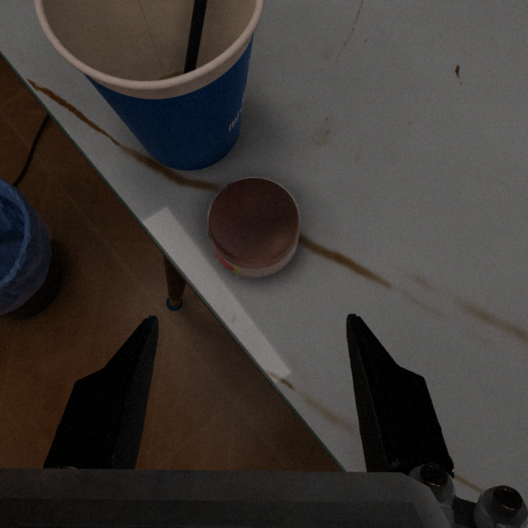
the black pen seen at column 199, row 23 side-to-side offset from the jaws (cm):
left: 2.6
pixel column 340, row 166 lateral side relative to the gripper:
right
viewer distance to the black pen seen at column 199, row 23 (cm):
25.8
the small round container seen at column 240, row 218 offset left or right of the jaws (cm):
left: 0.7
